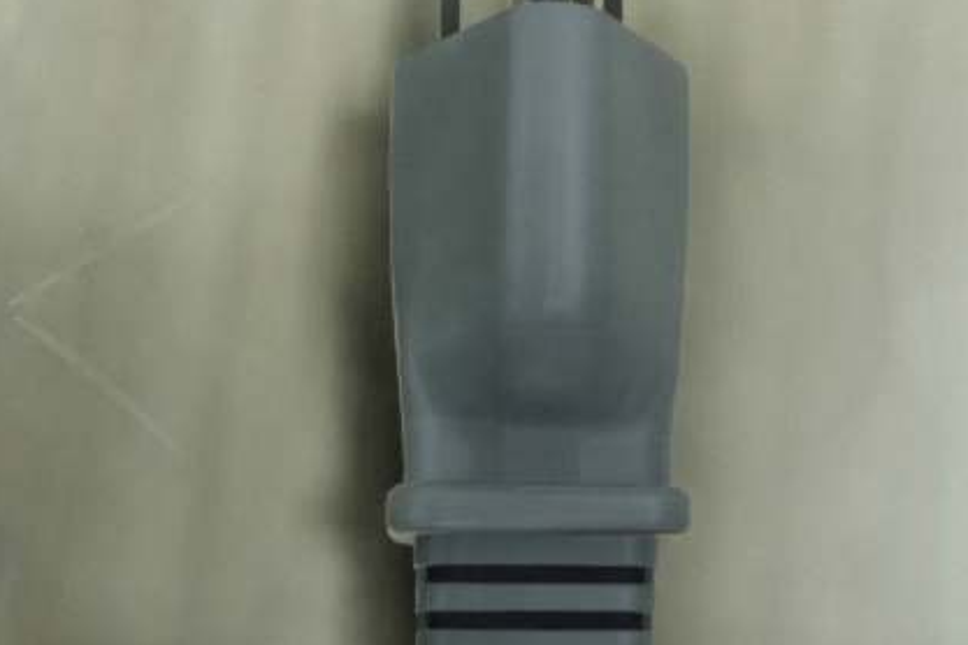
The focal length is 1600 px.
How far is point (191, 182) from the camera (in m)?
0.13
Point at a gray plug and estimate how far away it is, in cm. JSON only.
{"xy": [486, 207], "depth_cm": 10.8}
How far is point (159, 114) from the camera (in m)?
0.13
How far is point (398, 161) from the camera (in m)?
0.12
